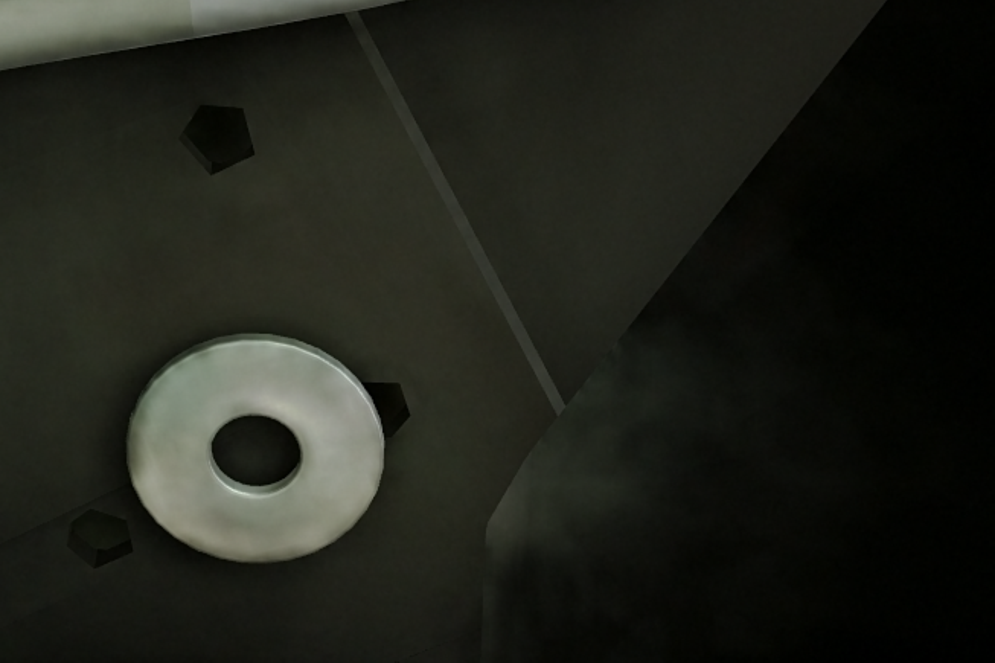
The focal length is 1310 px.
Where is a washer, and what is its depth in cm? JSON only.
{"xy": [331, 404], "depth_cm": 10.1}
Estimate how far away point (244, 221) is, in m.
0.10
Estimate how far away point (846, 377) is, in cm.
2.6
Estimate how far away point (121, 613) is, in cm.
10.9
